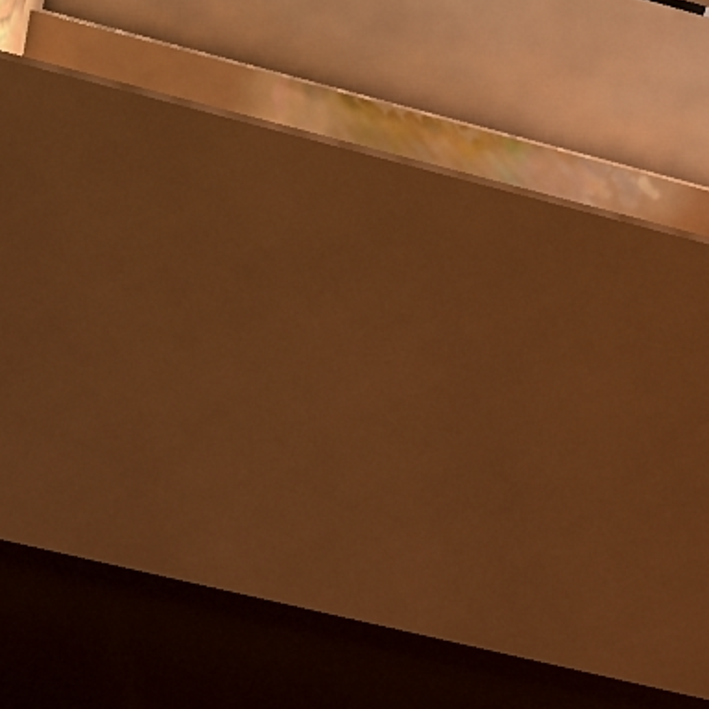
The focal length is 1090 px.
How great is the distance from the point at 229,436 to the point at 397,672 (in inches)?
3.26

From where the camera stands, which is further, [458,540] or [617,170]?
[617,170]

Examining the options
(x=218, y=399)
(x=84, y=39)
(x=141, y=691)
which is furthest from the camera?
(x=84, y=39)

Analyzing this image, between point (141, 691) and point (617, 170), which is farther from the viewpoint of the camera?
point (617, 170)

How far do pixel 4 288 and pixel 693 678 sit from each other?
226 mm

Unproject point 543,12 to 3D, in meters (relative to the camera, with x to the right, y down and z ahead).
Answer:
(0.099, -0.179, 0.566)

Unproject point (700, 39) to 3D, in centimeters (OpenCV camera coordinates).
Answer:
(18.3, -16.6, 57.1)

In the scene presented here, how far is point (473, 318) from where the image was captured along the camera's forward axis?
28.9cm

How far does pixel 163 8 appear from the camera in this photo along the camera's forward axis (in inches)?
22.26

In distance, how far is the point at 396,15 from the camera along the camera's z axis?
567 millimetres

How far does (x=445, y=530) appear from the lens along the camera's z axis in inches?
12.15

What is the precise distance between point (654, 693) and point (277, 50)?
378 millimetres

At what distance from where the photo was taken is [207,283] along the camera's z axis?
0.286 m

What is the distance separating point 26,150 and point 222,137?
50mm

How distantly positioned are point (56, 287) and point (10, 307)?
0.014 m

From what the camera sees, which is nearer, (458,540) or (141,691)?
(141,691)

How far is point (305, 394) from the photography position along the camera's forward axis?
296 millimetres

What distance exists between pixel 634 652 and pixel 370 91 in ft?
1.154

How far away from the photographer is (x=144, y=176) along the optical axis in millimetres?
277

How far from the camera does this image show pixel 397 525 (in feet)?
1.011

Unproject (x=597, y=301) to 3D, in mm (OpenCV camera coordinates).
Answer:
(64, -14, 288)

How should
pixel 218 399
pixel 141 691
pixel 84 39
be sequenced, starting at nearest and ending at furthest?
pixel 141 691 < pixel 218 399 < pixel 84 39

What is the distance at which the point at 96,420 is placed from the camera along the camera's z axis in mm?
298
